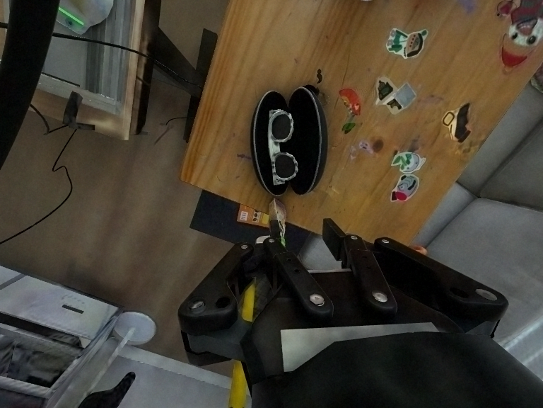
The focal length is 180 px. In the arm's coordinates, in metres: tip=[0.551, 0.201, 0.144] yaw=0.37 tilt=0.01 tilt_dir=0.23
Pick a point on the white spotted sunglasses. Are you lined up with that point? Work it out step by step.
White spotted sunglasses: at (277, 121)
Spot straight below the gripper: (281, 188)
Error right in the image ≈ -0.007 m
Error up in the image ≈ 0.113 m
Image right, in the arm's axes = (cos(yaw), sin(yaw)) = (cos(0.37), sin(0.37)) = (0.932, 0.362)
Image up, in the arm's axes = (-sin(yaw), cos(yaw)) = (-0.362, 0.932)
Move = error right × image right + error up × image up = -0.007 × (0.932, 0.362) + 0.113 × (-0.362, 0.932) = (-0.047, 0.103) m
Target = tip + move = (0.551, 0.201) + (-0.047, 0.103) = (0.504, 0.304) m
Distance to move = √((-0.047)² + 0.103²) = 0.113 m
Lined up (within 0.02 m)? 0.113 ≥ 0.02, so no
